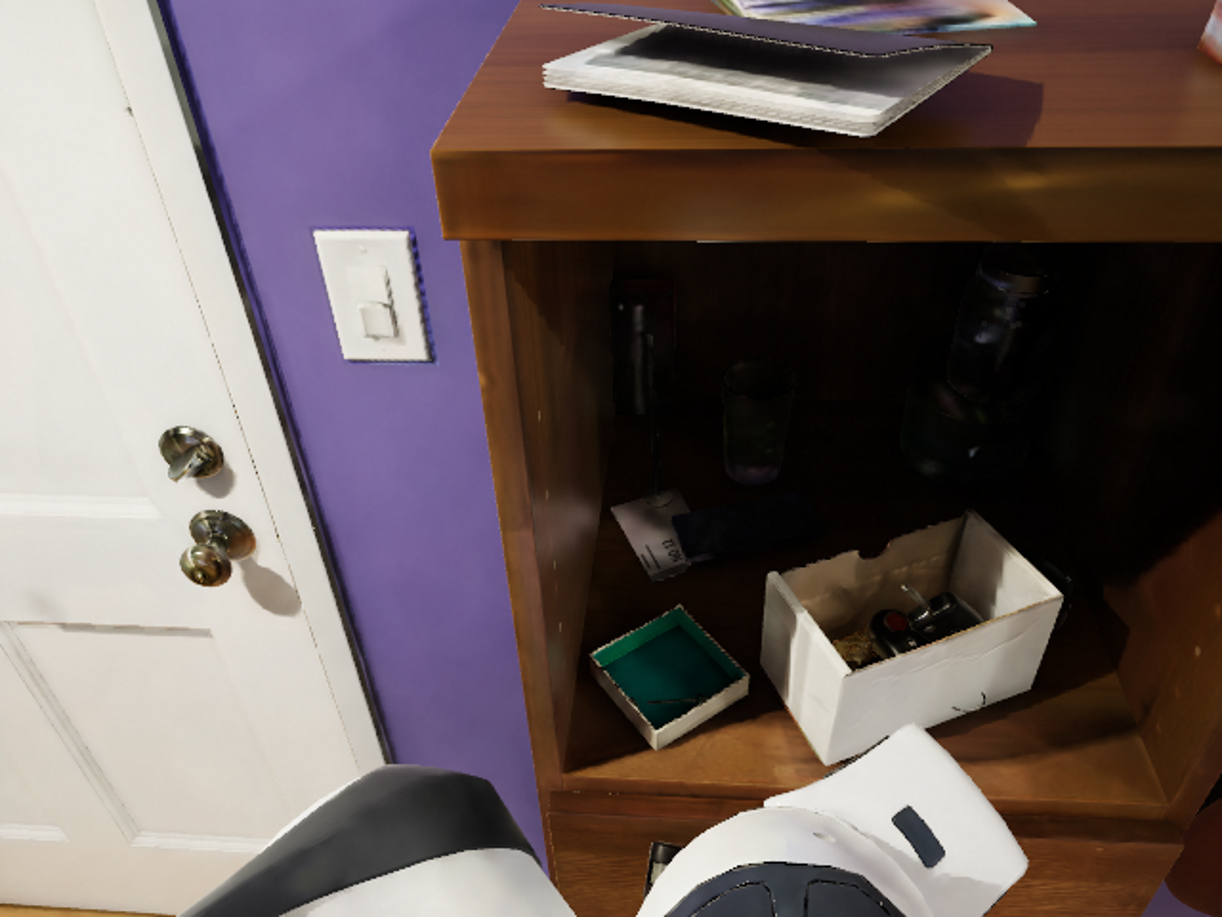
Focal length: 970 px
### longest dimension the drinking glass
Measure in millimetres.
97 mm.

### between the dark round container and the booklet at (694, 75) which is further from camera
The dark round container.

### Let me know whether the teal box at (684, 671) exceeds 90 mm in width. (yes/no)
No.

